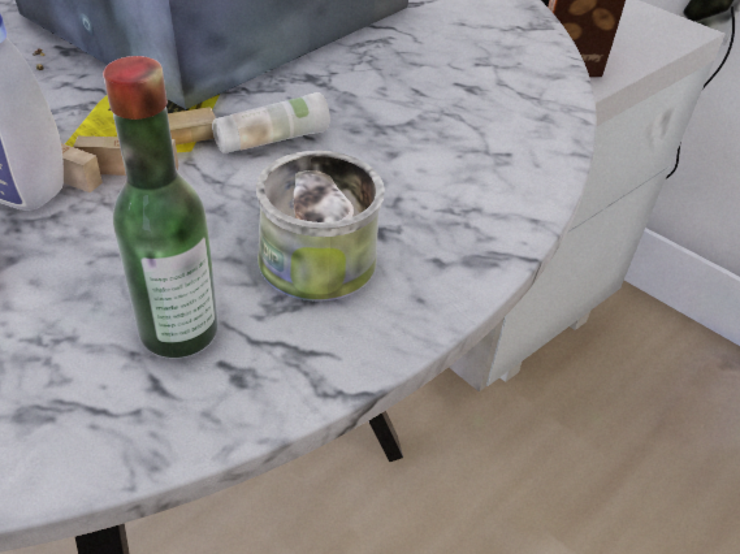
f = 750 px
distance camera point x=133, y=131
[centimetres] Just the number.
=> 34.3
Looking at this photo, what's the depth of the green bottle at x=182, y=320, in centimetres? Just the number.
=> 41.6
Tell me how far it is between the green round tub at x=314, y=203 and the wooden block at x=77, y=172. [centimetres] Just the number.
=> 19.4
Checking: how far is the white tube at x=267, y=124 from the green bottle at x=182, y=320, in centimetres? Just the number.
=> 22.7
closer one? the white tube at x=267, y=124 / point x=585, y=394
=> white tube at x=267, y=124
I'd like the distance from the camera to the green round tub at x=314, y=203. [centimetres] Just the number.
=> 47.7
